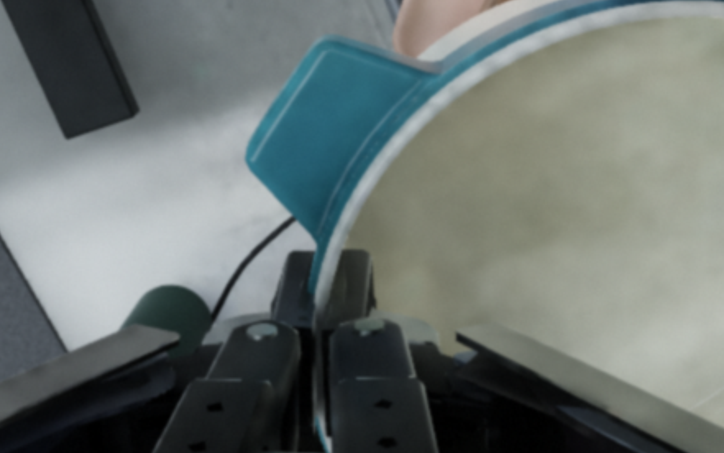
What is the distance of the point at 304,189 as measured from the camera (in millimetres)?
173

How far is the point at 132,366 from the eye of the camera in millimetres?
147

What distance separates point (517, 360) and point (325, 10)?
0.91 meters

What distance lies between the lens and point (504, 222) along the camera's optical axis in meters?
0.23

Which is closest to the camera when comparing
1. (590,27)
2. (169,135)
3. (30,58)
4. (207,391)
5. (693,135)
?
(207,391)

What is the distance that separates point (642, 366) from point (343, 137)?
0.11 meters

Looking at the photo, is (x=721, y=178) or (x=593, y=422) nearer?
(x=593, y=422)

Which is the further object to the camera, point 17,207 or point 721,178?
point 17,207

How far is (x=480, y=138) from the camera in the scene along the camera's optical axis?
223 mm

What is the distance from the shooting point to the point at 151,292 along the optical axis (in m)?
1.10

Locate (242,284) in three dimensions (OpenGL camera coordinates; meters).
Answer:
(-0.134, -0.065, -1.120)

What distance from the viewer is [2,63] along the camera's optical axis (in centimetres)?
104.5

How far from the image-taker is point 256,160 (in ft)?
0.56

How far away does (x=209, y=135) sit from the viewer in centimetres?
106.4

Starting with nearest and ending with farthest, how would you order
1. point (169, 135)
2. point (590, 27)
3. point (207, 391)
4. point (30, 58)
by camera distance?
point (207, 391) < point (590, 27) < point (30, 58) < point (169, 135)

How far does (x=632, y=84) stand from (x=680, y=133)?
0.02 meters

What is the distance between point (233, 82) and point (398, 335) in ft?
3.01

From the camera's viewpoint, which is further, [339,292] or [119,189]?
[119,189]

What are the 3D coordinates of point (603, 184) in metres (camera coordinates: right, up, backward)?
(0.055, 0.009, -0.227)

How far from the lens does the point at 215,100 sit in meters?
1.05

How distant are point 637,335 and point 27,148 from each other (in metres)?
0.94

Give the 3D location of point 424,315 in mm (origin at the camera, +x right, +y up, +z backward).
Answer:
(15, -21, -237)
